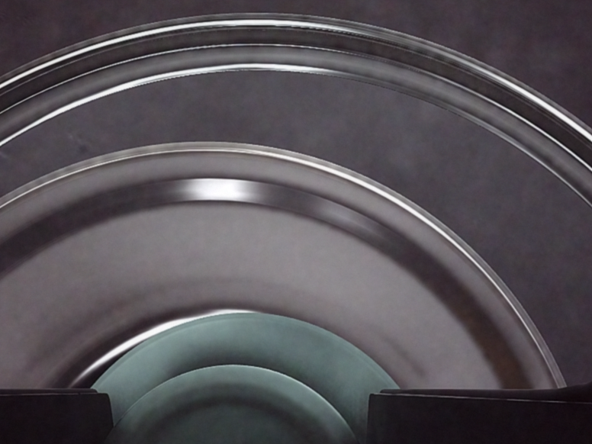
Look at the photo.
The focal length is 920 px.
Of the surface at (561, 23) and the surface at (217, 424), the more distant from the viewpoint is the surface at (561, 23).
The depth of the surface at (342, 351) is 11.9 cm.
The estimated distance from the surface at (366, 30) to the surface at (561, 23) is 26.4 cm.
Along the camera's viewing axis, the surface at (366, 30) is 15.0 cm out.
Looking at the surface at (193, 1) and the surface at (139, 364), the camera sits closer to the surface at (139, 364).
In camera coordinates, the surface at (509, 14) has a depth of 39.1 cm.
